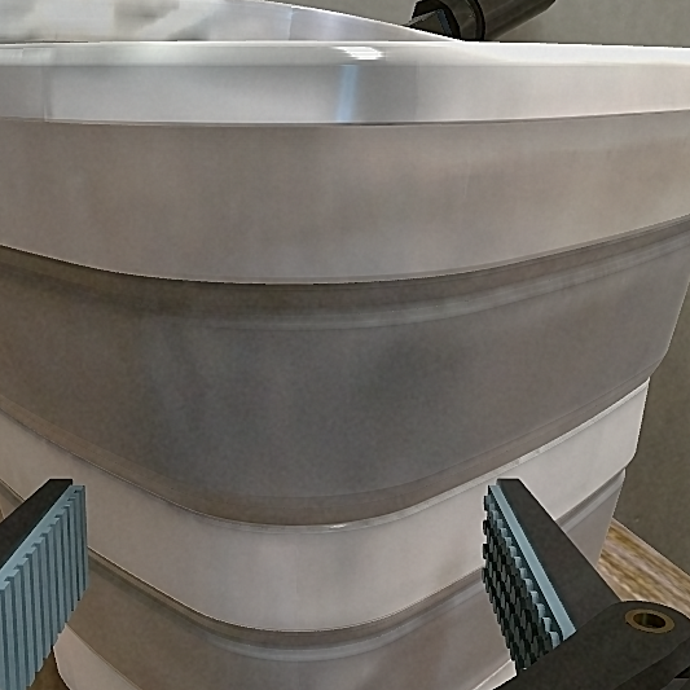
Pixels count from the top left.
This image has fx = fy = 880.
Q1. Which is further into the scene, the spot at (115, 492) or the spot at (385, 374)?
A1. The spot at (115, 492)

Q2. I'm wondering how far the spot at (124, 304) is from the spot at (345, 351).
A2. Around 42 mm

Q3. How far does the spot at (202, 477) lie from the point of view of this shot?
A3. Around 174 mm

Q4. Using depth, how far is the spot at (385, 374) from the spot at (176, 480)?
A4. Around 49 mm

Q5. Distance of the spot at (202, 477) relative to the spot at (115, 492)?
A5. Around 38 mm

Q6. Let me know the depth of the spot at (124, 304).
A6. Around 164 mm

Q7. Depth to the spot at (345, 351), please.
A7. Around 158 mm

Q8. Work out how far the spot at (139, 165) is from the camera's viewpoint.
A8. Around 144 mm

